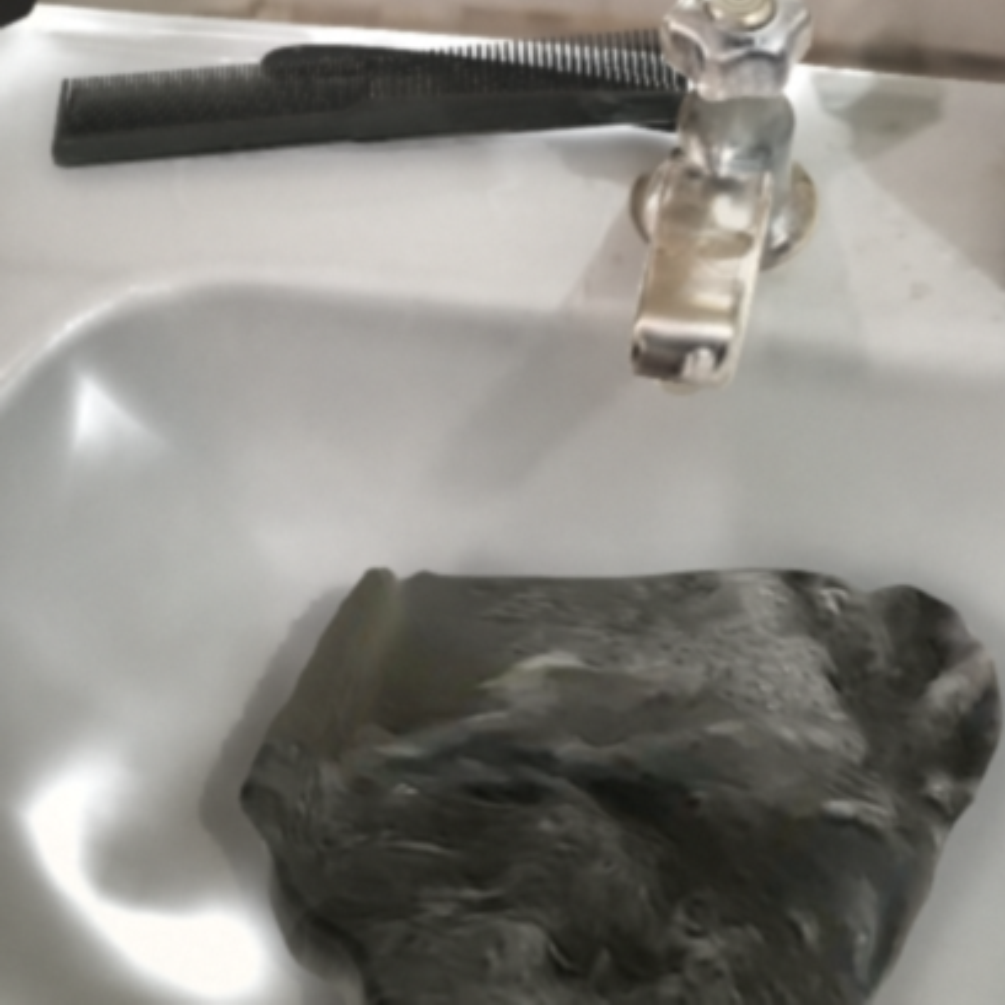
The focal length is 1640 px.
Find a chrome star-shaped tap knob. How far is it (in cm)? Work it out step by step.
Position in the image: (743, 13)
Edge pixels: (661, 34), (810, 34)
Apparent size = 810 - 661 = 149 px
Real size ~ 3.5 cm
Distance from the camera = focal length * real size / apparent size = 1640 * 3.5 / 149 = 38.5 cm
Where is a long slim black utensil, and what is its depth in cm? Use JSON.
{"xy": [347, 50], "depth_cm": 46.4}
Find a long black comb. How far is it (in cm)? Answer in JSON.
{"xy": [168, 131], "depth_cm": 44.6}
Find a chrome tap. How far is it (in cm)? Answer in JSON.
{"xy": [738, 224], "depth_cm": 39.1}
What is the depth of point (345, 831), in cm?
42.0
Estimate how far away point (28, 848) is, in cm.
40.2
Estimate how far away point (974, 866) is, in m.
0.455
